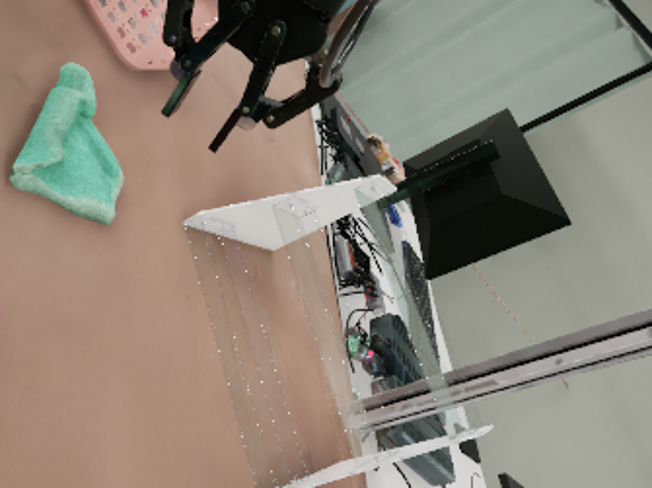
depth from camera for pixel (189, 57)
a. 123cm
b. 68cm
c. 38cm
c. 38cm
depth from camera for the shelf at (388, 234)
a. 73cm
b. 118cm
a. 73cm
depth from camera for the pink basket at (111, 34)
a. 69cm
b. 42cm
a. 69cm
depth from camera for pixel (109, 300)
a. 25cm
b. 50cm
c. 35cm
b. 50cm
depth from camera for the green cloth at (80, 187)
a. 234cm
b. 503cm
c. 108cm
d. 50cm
d. 50cm
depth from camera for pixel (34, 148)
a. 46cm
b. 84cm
a. 46cm
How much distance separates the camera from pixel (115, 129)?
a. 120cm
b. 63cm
b. 63cm
